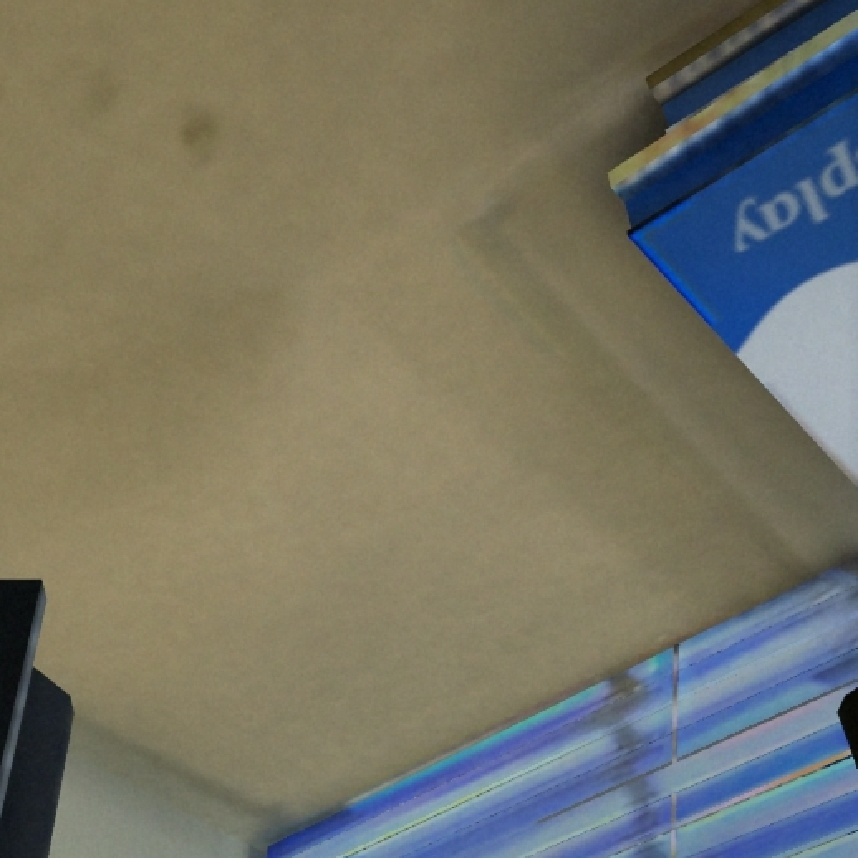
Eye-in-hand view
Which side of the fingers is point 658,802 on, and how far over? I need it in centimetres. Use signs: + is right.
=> 6.7
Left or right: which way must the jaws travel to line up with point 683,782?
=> right
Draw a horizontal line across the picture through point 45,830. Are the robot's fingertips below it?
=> no
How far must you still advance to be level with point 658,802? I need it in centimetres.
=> 6.9
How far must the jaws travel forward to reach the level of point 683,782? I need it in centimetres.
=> 7.1
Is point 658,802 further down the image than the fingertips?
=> yes
